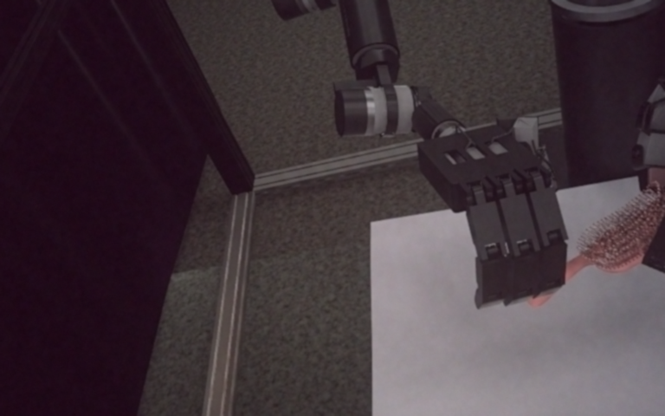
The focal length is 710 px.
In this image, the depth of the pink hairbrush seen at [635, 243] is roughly seventy-six centimetres.
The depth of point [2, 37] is one hundred sixty-eight centimetres.
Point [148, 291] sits two hundred fourteen centimetres from the camera.
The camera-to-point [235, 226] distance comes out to two hundred thirty-four centimetres.
